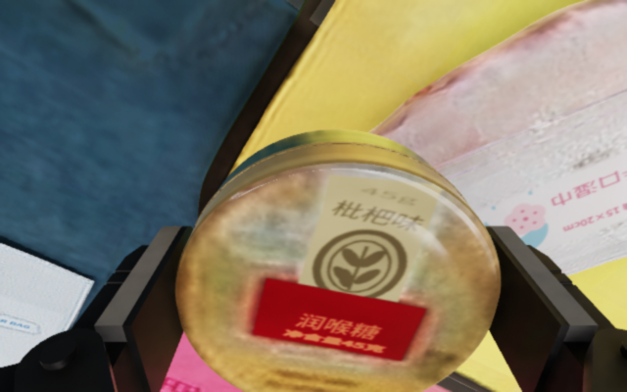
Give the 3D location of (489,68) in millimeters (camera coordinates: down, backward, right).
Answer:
(-44, -127, 61)

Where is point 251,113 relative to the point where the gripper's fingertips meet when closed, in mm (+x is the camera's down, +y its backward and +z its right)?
(-48, -43, -31)

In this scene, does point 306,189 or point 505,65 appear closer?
point 306,189

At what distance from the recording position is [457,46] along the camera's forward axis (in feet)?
0.468

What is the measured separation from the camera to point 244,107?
14.9 cm

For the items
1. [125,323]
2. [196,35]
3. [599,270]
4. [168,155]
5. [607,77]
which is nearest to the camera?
[125,323]

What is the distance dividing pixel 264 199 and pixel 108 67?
0.111 m

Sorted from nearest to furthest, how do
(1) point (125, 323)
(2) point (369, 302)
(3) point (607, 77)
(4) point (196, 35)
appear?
(1) point (125, 323), (2) point (369, 302), (3) point (607, 77), (4) point (196, 35)

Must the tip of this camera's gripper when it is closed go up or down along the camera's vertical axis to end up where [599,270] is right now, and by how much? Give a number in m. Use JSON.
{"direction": "down", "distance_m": 0.024}

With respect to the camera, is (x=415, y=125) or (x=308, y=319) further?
(x=415, y=125)

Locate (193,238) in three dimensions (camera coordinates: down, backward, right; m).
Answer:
(0.009, -0.080, -0.026)

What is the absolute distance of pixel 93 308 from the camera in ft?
0.247

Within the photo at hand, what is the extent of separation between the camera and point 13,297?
0.193m

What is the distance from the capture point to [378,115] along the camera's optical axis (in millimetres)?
154

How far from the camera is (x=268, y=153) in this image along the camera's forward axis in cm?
8.9

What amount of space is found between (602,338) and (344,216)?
0.161ft

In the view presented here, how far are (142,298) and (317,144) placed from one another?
47 mm

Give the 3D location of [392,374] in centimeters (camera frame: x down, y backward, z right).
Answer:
(4.9, -10.1, 2.2)

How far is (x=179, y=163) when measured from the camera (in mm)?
165

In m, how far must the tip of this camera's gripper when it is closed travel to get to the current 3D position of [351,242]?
0.025

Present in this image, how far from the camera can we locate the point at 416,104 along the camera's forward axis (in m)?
0.137

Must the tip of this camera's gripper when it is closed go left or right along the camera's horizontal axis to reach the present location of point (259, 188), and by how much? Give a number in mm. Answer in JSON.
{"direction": "left", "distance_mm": 17}

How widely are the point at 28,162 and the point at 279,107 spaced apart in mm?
114

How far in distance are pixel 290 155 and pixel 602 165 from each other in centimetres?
11.9

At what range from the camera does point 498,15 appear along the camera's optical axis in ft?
0.452

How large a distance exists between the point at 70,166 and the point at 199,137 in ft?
0.197

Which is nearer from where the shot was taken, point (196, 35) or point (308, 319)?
point (308, 319)
